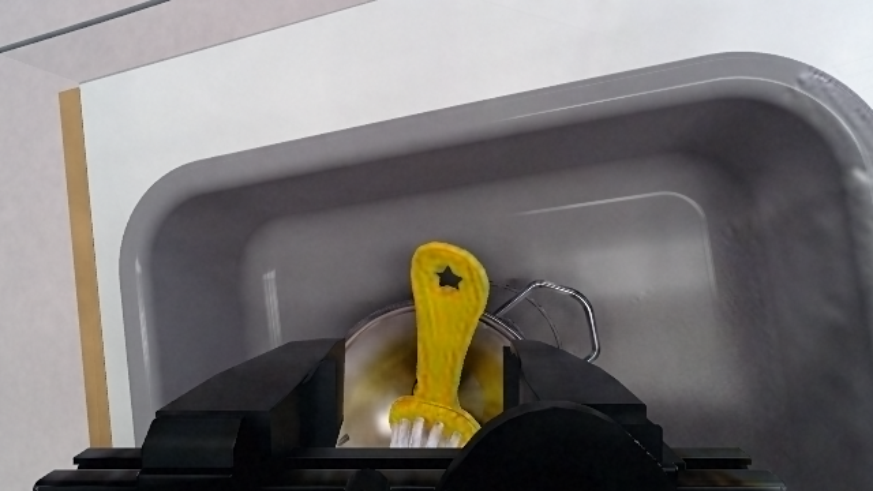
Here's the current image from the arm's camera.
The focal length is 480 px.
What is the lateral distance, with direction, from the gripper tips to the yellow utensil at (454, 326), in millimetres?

Right: 10 mm.

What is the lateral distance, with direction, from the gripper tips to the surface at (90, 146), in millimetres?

Left: 133 mm.

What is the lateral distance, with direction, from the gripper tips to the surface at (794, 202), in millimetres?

Right: 114 mm.

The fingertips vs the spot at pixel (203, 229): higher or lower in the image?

Lower.

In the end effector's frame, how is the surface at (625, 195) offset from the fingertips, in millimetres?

Right: 80 mm, then up: 50 mm, then forward: 83 mm.

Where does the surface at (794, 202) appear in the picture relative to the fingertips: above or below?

Above.

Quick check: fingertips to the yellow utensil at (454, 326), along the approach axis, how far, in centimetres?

6.1 cm.

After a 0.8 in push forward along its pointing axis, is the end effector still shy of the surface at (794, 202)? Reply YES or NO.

YES.

